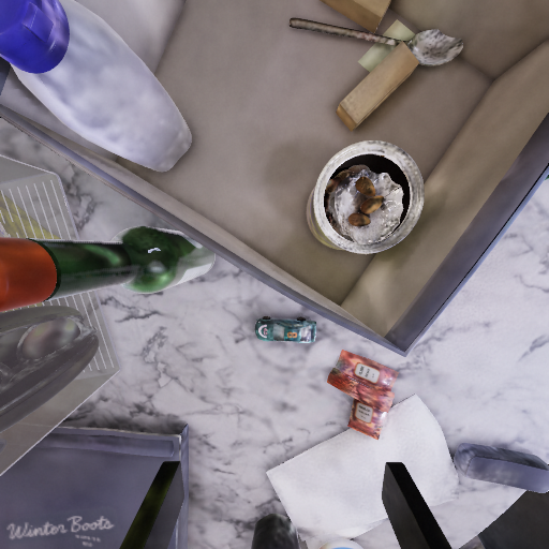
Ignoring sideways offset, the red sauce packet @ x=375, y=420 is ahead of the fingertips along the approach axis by 0.129 m.
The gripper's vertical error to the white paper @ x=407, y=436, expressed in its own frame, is 0.146 m down.
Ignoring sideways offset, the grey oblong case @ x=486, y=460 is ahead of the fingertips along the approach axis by 0.115 m.
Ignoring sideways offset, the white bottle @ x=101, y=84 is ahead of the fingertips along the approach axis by 0.059 m.
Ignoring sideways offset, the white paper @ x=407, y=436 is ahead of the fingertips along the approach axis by 0.130 m.
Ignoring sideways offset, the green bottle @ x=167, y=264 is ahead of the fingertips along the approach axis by 0.056 m.
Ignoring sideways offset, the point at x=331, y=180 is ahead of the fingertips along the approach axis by 0.112 m.
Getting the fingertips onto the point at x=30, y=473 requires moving 0.313 m left, 0.195 m down and 0.124 m forward.
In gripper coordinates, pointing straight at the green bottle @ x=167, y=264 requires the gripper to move up.
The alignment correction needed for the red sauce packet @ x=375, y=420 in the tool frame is 0.120 m right and 0.120 m down.
